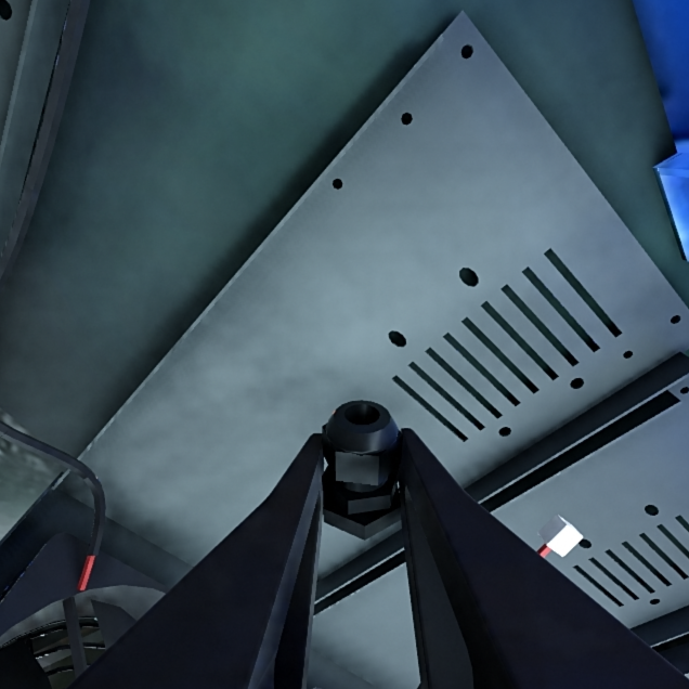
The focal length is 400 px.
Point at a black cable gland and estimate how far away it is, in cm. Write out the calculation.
Location: (348, 480)
Edge pixels: (362, 400), (362, 539)
Apparent size = 539 - 400 = 139 px
True size: about 3.5 cm
Depth = focal length * true size / apparent size = 400 * 3.5 / 139 = 10.1 cm
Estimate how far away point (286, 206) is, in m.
0.112
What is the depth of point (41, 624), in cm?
12.6
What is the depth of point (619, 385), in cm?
12.5
